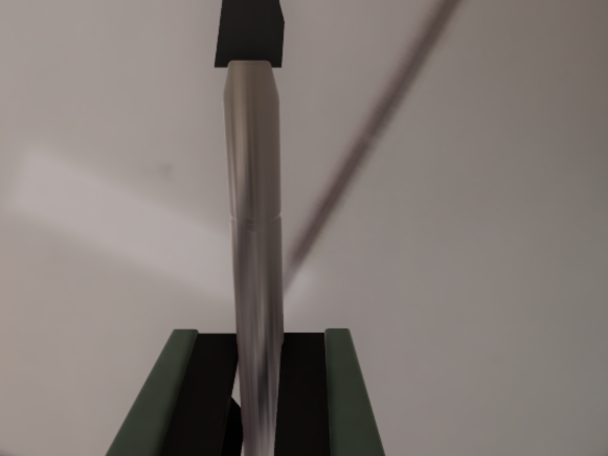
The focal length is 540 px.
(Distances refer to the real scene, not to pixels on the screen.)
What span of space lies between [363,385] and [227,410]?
21 millimetres

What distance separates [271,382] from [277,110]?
47 mm

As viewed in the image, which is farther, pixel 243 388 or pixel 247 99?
pixel 243 388

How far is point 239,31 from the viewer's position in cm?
7.3

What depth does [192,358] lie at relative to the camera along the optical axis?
0.295ft

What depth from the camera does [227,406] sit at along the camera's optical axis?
0.268 feet

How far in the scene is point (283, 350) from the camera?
92 mm

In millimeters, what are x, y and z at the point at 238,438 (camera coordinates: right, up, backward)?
(-12, -38, -97)

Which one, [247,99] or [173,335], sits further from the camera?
[173,335]

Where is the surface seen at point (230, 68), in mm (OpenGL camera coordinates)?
(-10, 22, -74)

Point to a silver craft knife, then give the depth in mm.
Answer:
[253, 32], 73 mm

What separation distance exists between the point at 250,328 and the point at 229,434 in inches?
0.83

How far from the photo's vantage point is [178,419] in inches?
3.05

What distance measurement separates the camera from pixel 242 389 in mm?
96

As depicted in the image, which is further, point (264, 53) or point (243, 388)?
point (243, 388)

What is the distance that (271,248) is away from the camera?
8.4 centimetres

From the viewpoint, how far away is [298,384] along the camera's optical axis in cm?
8.4

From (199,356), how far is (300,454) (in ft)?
0.088
